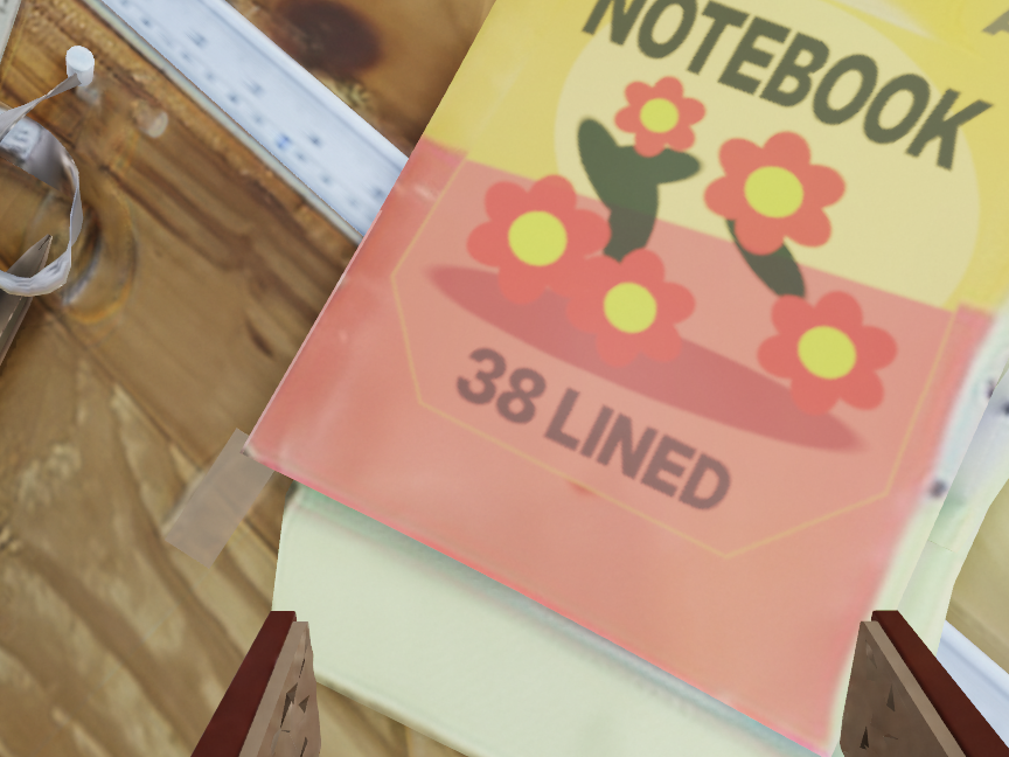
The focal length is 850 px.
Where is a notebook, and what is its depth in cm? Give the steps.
Location: (766, 416)
Edges: (446, 92), (998, 381)
Span in pixels = √((998 - 446)² + (381 - 92)²) = 623 px
True span ≈ 15.9 cm
Depth = focal length · true span / span in pixels = 850 · 15.9 / 623 = 21.7 cm
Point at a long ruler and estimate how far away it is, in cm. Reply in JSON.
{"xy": [333, 172], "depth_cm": 24.4}
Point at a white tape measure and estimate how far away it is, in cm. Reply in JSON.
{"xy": [11, 138], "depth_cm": 25.5}
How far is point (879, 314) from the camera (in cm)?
20.8
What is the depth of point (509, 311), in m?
0.220
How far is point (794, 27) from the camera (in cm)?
22.4
